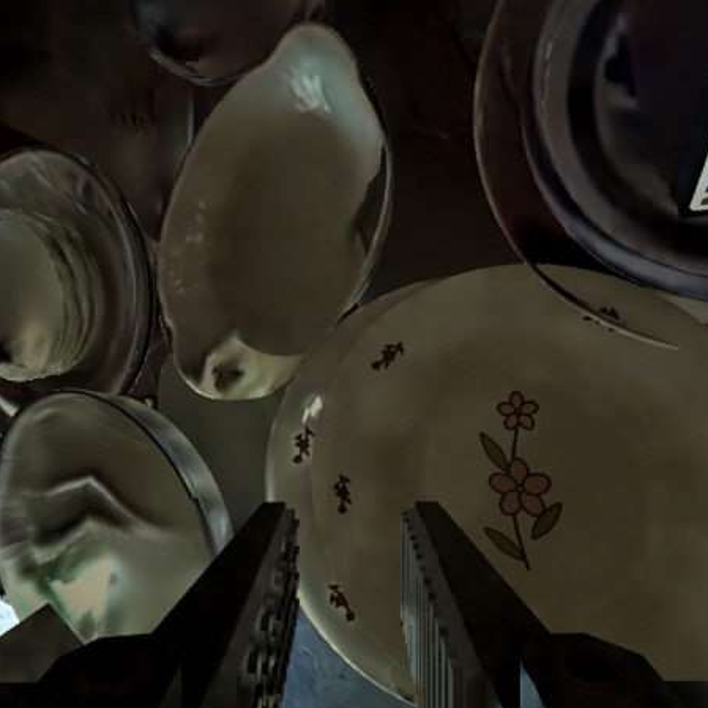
Straight-line range from the fingertips to the spot at (552, 193): 15 cm.
The gripper's remaining advance to be level with the floral plate at (309, 377) is 15 cm.
To aim the arm at the floral plate at (309, 377), jog it 2 cm to the left and 3 cm up.
The lateral offset of the spot at (656, 194) from the gripper fingertips is 11 cm to the right.
To bring the tool in line with the spot at (516, 229), nudge it right.
The approach depth from the fingertips to the spot at (516, 229) is about 11 cm.
